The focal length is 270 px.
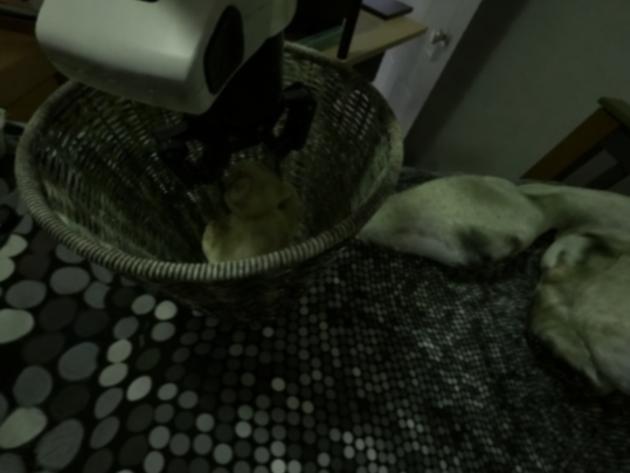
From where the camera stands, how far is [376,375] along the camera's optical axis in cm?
39.0

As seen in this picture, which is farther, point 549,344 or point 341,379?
point 549,344

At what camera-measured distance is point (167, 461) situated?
27.4 centimetres

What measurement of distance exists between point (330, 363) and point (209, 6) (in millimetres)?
394

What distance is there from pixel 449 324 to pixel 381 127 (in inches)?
14.76

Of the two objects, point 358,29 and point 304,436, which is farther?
point 358,29

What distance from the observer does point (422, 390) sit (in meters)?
0.387

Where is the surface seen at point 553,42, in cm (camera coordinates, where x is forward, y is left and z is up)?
(101.2, -83.0, 68.1)

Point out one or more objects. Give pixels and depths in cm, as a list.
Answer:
- wicker basket (333, 230): 15.4 cm

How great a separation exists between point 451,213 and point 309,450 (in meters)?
0.410

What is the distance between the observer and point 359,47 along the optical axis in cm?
95.8

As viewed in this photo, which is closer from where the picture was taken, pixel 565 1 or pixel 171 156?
pixel 171 156

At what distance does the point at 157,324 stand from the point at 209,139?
282 millimetres

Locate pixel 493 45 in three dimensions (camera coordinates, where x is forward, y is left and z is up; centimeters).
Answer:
(125.9, -78.5, 85.2)

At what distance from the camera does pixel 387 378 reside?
38.9cm

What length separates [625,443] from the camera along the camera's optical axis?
412 mm

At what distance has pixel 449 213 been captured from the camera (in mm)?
476

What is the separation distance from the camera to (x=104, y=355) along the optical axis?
315 millimetres
